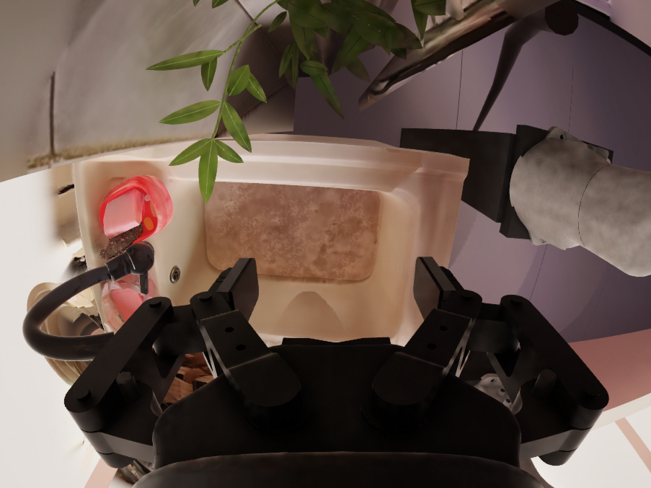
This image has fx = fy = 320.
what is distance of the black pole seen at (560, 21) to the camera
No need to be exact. about 18cm
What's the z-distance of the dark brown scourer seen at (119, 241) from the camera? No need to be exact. about 40cm
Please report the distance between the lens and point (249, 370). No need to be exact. about 6cm
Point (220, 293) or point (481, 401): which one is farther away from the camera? point (220, 293)
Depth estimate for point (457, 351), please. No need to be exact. about 7cm
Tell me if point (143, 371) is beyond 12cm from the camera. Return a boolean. false
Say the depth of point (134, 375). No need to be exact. about 7cm
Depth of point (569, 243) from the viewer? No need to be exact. about 33cm
